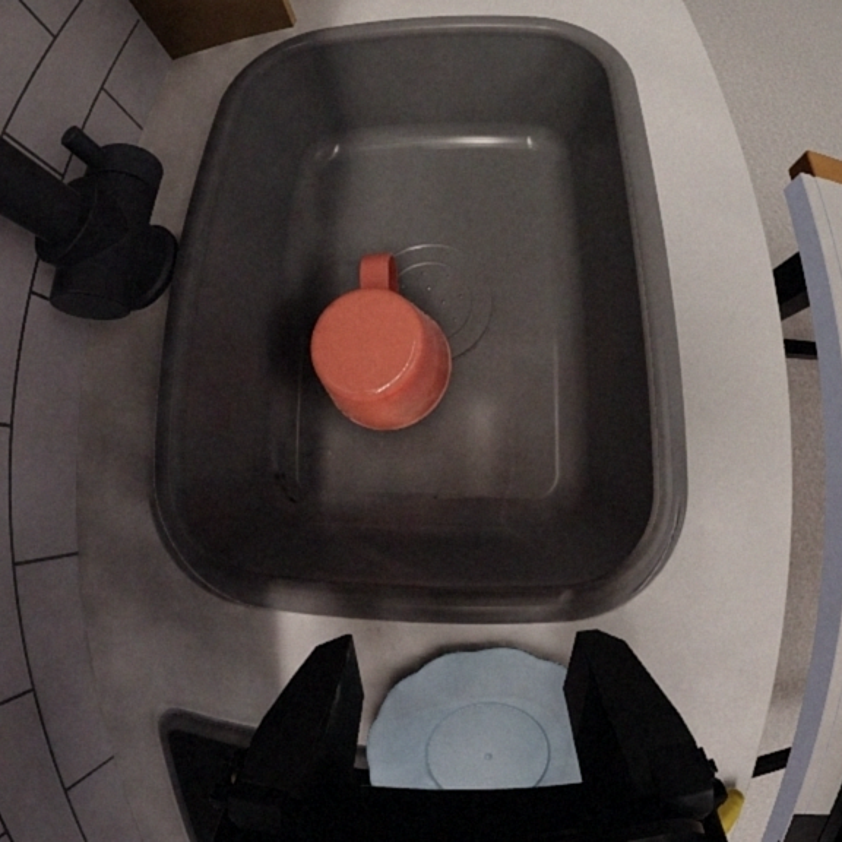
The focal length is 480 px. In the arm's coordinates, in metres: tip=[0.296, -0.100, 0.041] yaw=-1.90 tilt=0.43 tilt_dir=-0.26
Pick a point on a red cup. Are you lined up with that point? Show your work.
Red cup: at (389, 366)
Spot straight below the gripper: (470, 628)
Gap right in the picture ≈ -0.029 m
Gap up in the picture ≈ 0.086 m
Picture right, in the arm's axes = (cos(yaw), sin(yaw)) = (cos(-1.90), sin(-1.90)) = (-0.323, -0.946)
Picture up, in the arm's axes = (-sin(yaw), cos(yaw)) = (0.946, -0.323)
Move = gap right * picture right + gap up * picture up = -0.029 * (-0.323, -0.946) + 0.086 * (0.946, -0.323) = (0.091, 0.000) m
Goal = tip + move = (0.296, -0.100) + (0.091, 0.000) = (0.387, -0.100) m
Distance to move = sqrt(0.091^2 + 0.000^2) = 0.091 m
Lined up (within 0.02 m)? 0.091 >= 0.02, so no
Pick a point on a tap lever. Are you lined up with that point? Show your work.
Tap lever: at (113, 162)
Spot straight below the gripper: (470, 628)
Gap right in the picture ≈ -0.123 m
Gap up in the picture ≈ 0.152 m
Picture right, in the arm's axes = (cos(yaw), sin(yaw)) = (cos(-1.90), sin(-1.90)) = (-0.323, -0.946)
Picture up, in the arm's axes = (-sin(yaw), cos(yaw)) = (0.946, -0.323)
Move = gap right * picture right + gap up * picture up = -0.123 * (-0.323, -0.946) + 0.152 * (0.946, -0.323) = (0.184, 0.067) m
Goal = tip + move = (0.296, -0.100) + (0.184, 0.067) = (0.480, -0.033) m
Distance to move = sqrt(0.184^2 + 0.067^2) = 0.196 m
Lined up (within 0.02 m)? 0.196 >= 0.02, so no
